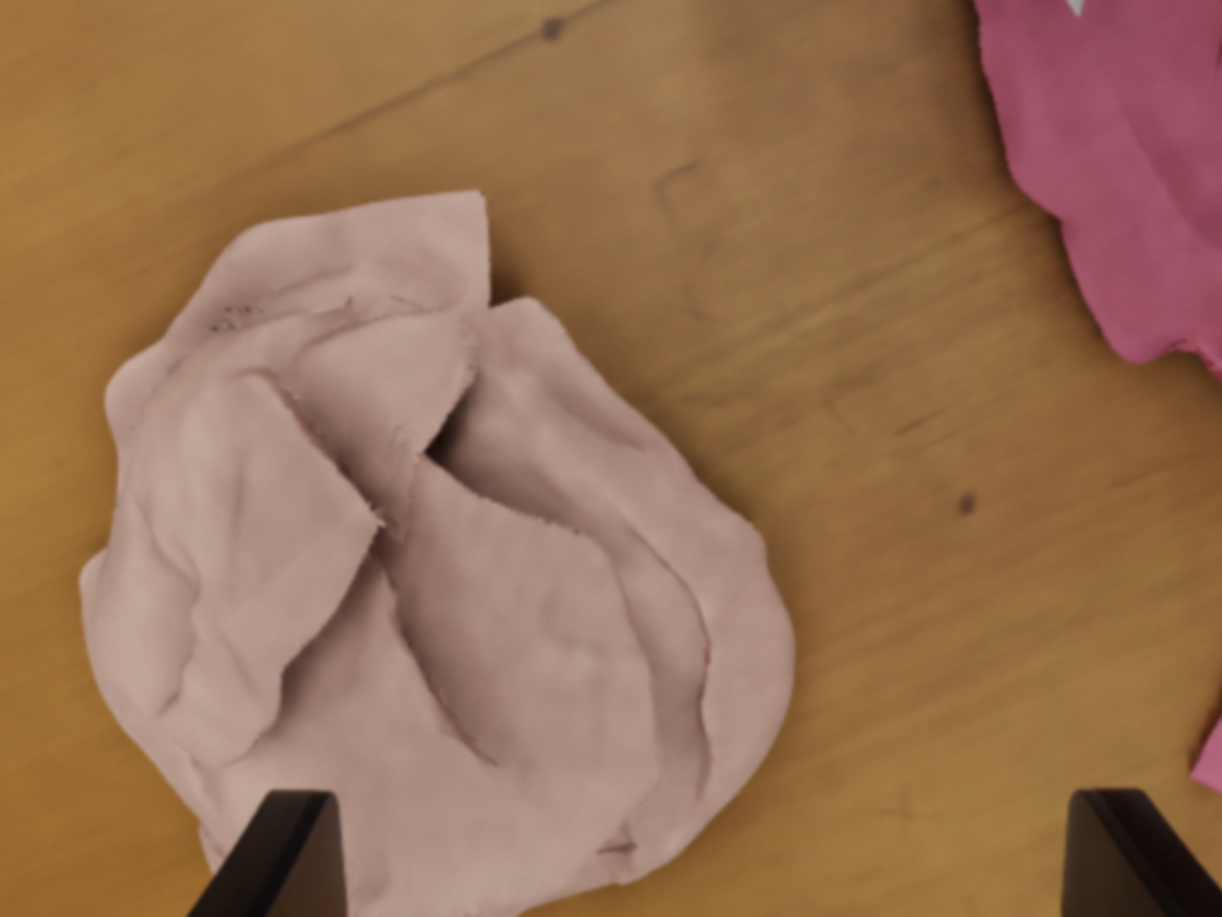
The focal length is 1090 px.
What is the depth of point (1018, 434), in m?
0.26
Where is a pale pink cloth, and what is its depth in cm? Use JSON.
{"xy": [475, 480], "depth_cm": 21.9}
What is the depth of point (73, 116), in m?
0.24
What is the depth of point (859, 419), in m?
0.26
